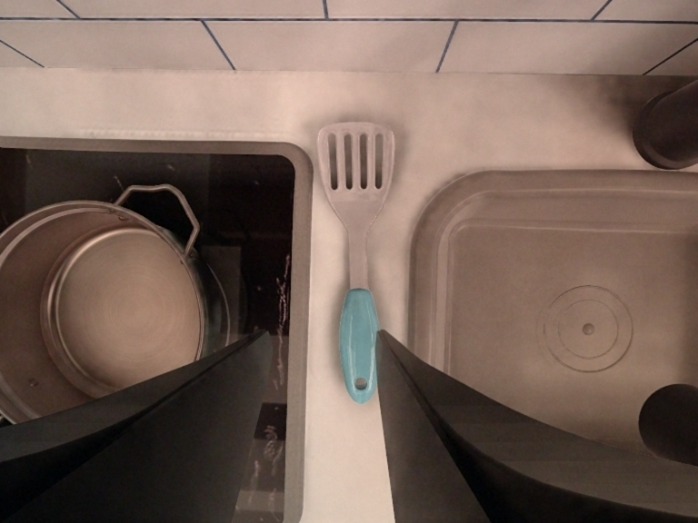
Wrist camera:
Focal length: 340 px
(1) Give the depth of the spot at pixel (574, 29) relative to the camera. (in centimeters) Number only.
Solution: 13.4
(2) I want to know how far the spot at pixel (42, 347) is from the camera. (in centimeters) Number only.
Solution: 16.3
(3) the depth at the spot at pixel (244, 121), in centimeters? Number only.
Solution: 17.1
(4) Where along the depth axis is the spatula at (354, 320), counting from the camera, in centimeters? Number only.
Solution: 15.9
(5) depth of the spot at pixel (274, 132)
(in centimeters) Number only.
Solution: 17.0
